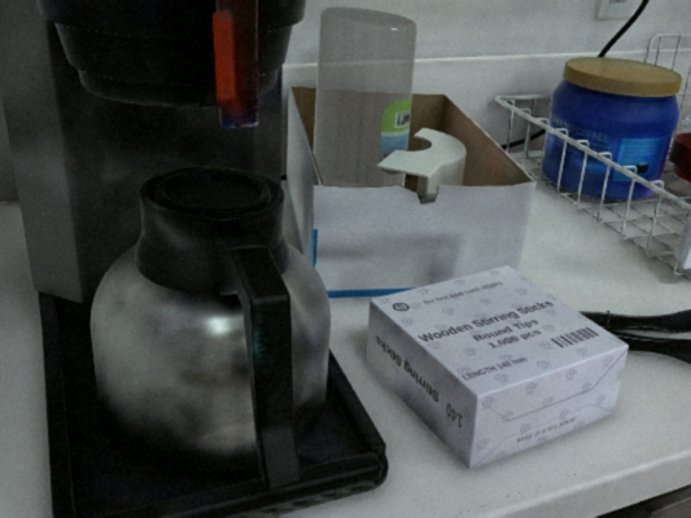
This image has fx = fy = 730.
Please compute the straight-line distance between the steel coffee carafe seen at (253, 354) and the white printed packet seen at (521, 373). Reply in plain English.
It's about 0.209 meters.
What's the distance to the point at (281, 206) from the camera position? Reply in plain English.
Close to 0.472 meters.
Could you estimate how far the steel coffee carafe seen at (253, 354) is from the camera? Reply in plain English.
0.400 meters or so.
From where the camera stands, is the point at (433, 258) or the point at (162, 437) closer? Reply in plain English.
The point at (162, 437), by the look of it.
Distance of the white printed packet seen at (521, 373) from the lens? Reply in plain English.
Roughly 0.513 meters.
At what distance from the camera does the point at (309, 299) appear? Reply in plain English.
I'd say 0.485 meters.
